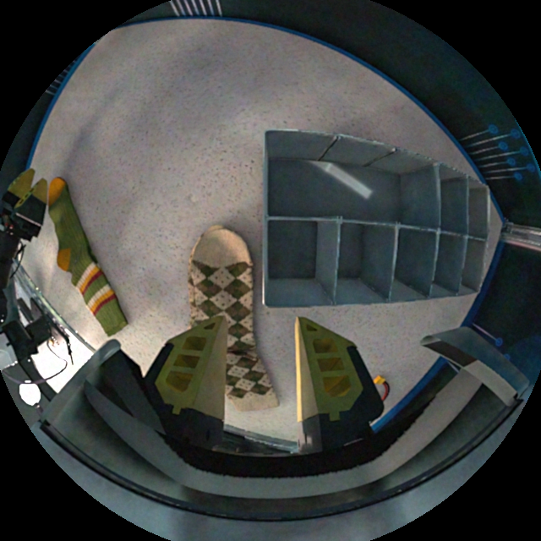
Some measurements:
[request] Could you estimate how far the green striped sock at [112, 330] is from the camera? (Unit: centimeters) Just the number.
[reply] 26.5
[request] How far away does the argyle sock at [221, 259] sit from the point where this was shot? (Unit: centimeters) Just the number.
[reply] 22.8
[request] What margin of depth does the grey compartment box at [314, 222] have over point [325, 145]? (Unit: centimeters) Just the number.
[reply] 6.7
